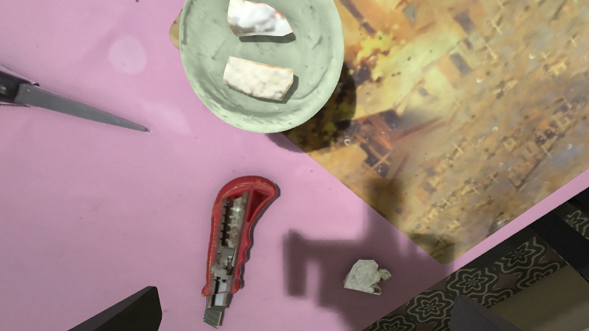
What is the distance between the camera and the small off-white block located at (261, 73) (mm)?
149 mm.
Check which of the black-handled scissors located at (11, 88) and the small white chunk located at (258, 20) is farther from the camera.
The black-handled scissors.
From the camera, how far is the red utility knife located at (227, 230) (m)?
0.281 m.
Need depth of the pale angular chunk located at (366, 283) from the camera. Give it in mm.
313 mm.
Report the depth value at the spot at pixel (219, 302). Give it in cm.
32.8 cm.
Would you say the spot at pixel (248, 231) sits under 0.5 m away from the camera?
Yes.
